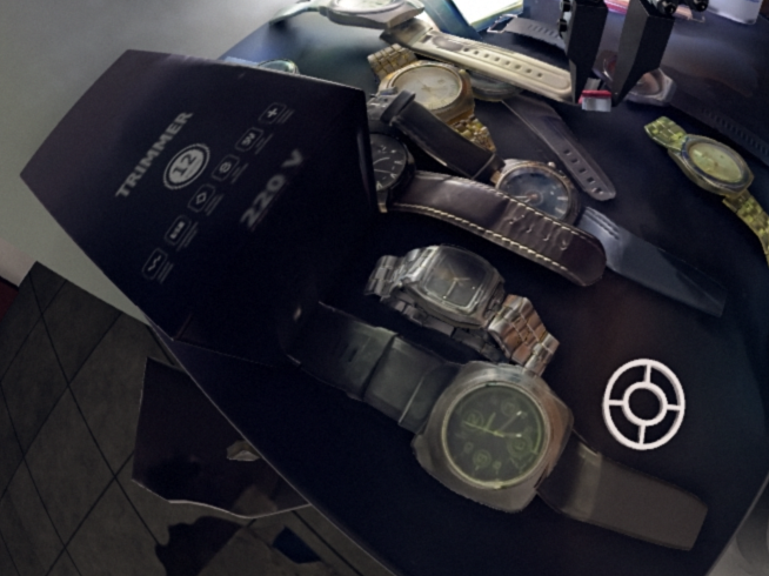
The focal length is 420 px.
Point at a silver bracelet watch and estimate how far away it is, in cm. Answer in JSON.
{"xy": [439, 272], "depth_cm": 18.0}
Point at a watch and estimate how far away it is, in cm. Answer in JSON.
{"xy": [528, 440], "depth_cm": 14.9}
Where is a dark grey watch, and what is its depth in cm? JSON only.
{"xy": [653, 87], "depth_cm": 22.9}
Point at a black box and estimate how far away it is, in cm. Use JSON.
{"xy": [273, 196], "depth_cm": 12.4}
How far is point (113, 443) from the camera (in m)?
0.776
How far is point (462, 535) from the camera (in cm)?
15.2
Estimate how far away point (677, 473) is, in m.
0.149
